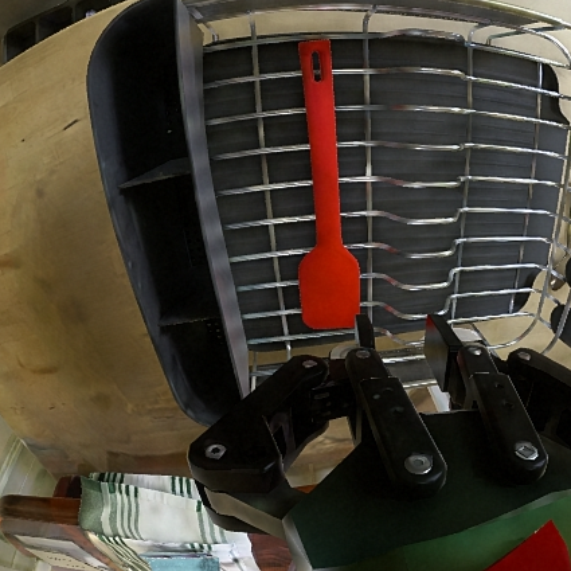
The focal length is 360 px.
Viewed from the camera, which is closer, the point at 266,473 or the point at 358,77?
the point at 266,473

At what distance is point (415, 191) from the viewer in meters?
0.319

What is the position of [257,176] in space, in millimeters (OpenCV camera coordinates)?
(-26, -95, 309)

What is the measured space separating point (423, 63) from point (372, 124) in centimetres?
7.6

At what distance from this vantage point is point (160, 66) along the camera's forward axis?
0.769 feet

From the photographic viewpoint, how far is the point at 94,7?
1.258ft

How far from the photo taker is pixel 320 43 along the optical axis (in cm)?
23.3

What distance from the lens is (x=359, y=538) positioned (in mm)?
55

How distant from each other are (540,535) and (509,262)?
0.400 meters

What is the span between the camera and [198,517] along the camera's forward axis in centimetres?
34.9

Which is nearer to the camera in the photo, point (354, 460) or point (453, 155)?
point (354, 460)

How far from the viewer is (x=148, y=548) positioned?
0.365 m

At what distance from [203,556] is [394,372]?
326 millimetres

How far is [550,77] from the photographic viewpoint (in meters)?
0.254

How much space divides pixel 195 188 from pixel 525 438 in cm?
18.7

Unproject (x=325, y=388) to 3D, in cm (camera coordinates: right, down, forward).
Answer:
(1.3, 3.3, 11.3)

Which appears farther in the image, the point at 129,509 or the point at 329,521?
the point at 129,509

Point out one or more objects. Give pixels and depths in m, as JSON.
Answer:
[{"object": "red spatula", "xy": [339, 286], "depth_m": 0.327}, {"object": "black utensil holder", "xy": [130, 113], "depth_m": 0.202}, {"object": "dish drying rack", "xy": [444, 4], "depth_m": 0.188}]
